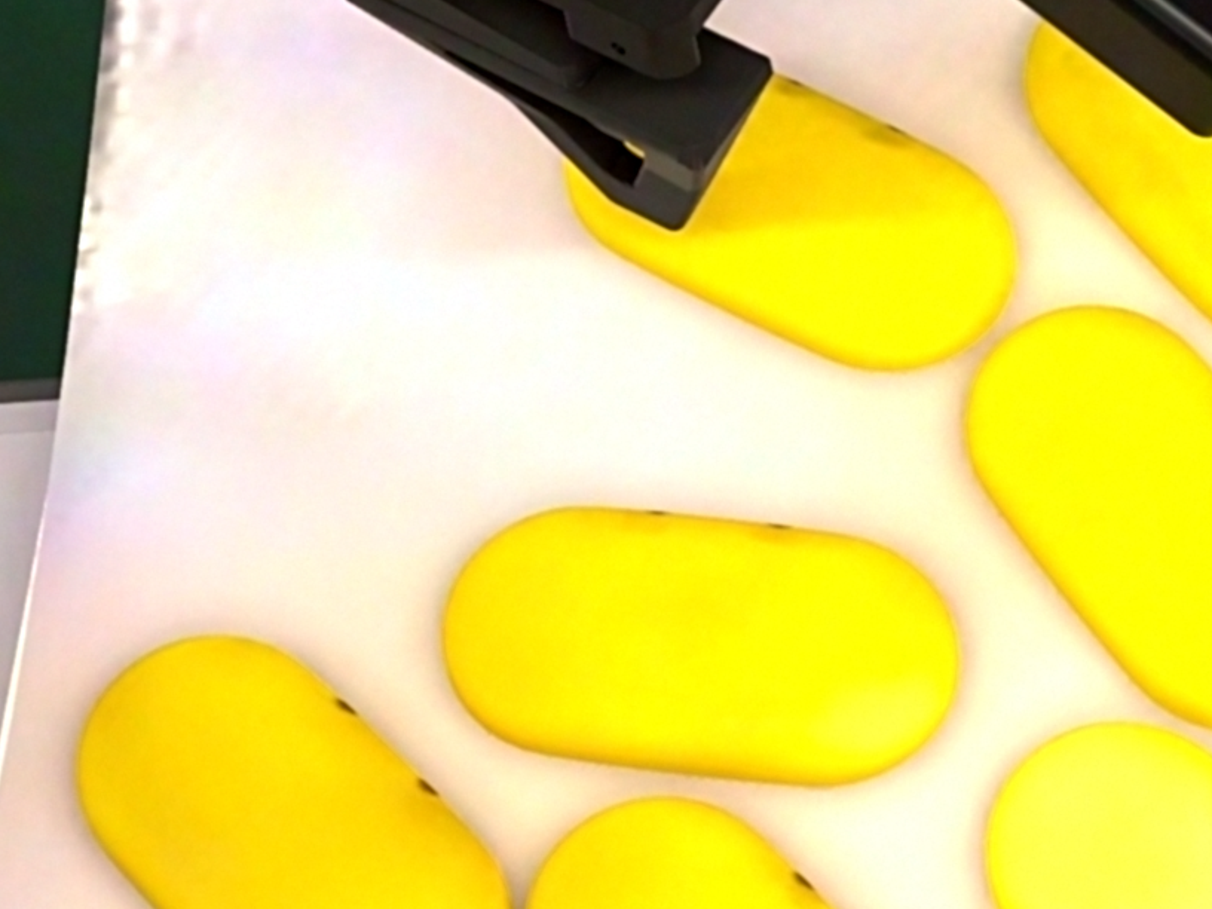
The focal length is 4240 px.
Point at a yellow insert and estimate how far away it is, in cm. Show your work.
Position in the image: (859, 623)
Opposite edges: (442, 615), (959, 676)
Size in the image = sqrt((959 - 442)**2 + (676 - 615)**2) = 521 px
Physical size ~ 8.2 cm
Distance = focal length * physical size / size in the image = 4240 * 8.2 / 521 = 66.7 cm
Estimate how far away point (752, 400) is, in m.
0.694
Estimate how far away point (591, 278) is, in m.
0.709
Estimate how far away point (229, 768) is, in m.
0.649
